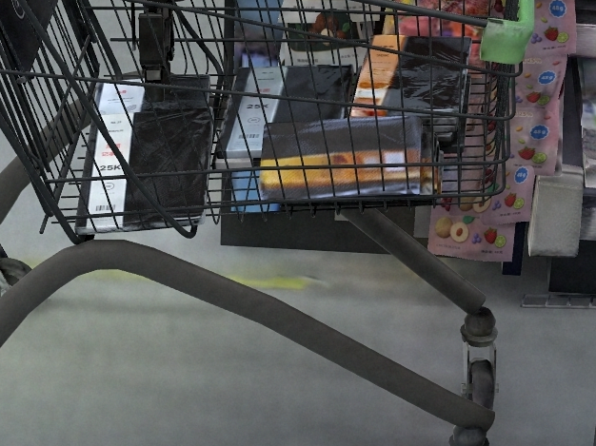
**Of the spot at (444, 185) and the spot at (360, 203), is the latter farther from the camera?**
Nope

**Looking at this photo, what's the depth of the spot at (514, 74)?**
About 2.51 metres

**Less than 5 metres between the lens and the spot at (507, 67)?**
Yep

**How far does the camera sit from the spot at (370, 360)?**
About 2.75 metres

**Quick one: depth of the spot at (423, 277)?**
About 3.02 metres

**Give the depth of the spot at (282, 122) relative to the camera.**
About 2.66 metres

